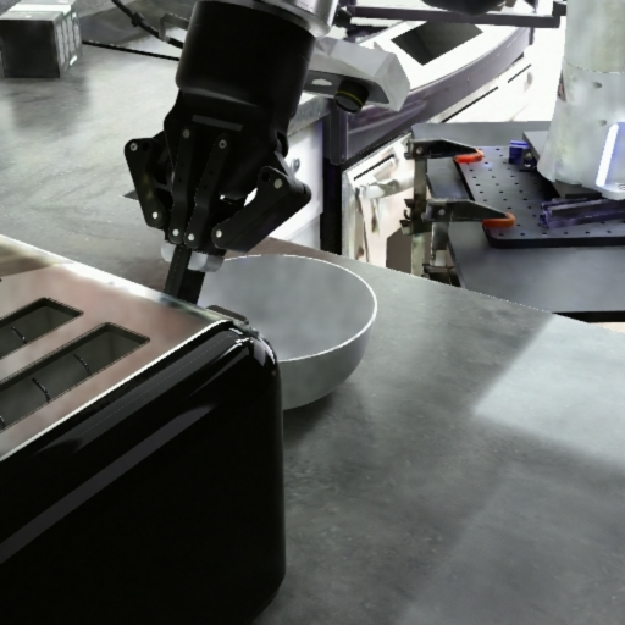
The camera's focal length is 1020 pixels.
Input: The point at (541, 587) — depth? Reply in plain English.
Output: In camera coordinates, the point at (541, 587) has a depth of 61.9 centimeters.
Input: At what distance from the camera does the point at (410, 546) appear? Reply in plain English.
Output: The distance between the lens and the point at (410, 546) is 65.1 centimeters.
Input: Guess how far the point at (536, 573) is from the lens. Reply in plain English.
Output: The estimated depth of the point at (536, 573) from the camera is 62.9 centimeters.
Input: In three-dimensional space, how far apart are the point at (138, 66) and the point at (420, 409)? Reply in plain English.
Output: As the crow flies, the point at (138, 66) to the point at (420, 409) is 99.2 centimeters.
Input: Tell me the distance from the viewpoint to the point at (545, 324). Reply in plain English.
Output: The point at (545, 324) lies at roughly 89.1 centimeters from the camera.
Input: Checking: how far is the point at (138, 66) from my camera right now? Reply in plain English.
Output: Along the camera's viewing axis, the point at (138, 66) is 158.7 centimeters out.
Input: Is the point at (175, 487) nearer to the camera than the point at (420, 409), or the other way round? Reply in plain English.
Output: In the depth comparison of the point at (420, 409) and the point at (175, 487), the closer one is the point at (175, 487).
